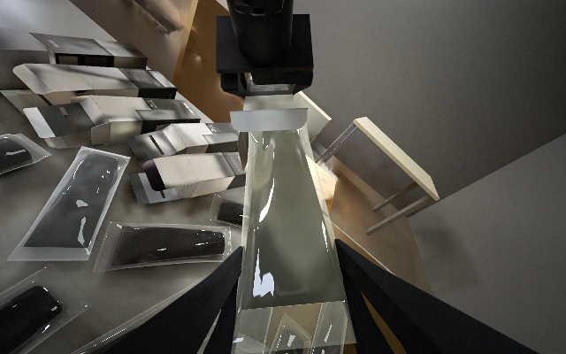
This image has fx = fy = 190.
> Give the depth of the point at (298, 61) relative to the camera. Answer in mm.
201 mm or so.
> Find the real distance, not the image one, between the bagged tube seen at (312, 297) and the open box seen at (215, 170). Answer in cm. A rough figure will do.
roughly 31 cm
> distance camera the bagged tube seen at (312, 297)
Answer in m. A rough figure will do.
0.09 m or so.
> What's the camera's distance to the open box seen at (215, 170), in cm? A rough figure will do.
Maybe 36 cm.
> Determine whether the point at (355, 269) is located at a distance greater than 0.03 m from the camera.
yep
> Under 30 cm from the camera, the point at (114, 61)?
nope
